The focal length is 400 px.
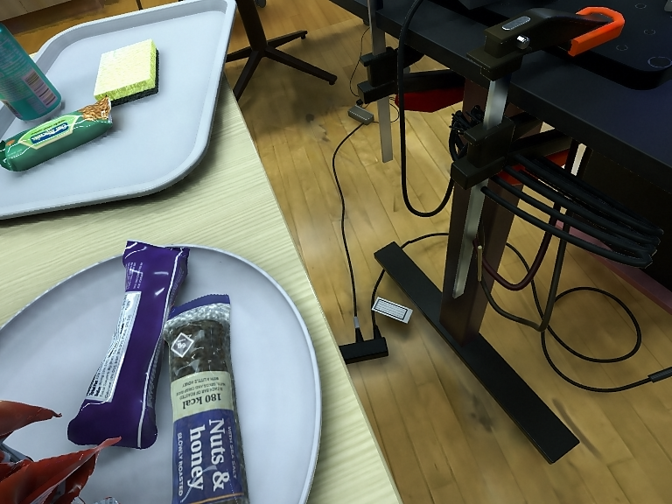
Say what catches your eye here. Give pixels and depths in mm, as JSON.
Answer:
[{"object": "nut bar", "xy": [197, 424], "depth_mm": 223}, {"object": "purple snack bar", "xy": [147, 298], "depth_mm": 268}, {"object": "green snack bar", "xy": [30, 155], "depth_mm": 427}, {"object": "gray plate", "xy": [287, 473], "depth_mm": 218}]

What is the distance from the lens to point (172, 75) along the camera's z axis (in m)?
0.506

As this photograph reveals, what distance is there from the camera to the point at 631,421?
32.40 inches

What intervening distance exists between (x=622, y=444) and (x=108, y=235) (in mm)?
985

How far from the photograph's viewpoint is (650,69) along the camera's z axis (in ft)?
0.792

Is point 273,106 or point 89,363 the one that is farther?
point 273,106

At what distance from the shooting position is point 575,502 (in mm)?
760

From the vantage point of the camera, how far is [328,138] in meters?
1.528

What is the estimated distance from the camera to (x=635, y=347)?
87.8 centimetres

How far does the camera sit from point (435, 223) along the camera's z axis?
1.206 m

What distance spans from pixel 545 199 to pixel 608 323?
0.407m

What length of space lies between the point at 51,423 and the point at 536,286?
3.436ft

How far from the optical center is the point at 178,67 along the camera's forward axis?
0.516 m

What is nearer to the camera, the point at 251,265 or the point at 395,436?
the point at 251,265

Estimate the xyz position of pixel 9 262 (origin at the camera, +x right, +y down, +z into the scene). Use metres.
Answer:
(-0.298, 0.009, 0.363)

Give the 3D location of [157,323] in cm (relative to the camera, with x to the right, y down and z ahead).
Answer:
(-11.7, 4.7, 26.1)

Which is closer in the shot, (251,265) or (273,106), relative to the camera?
(251,265)

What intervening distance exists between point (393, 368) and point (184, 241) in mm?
741
